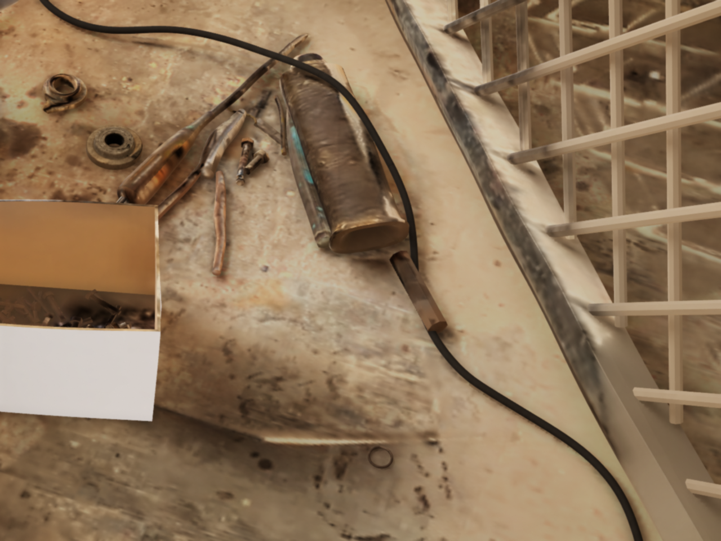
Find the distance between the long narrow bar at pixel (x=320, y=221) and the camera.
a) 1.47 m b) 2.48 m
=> a)
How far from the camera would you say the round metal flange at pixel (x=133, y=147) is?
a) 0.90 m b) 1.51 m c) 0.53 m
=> b)
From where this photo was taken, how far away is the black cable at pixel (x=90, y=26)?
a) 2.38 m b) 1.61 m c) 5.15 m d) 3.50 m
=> b)
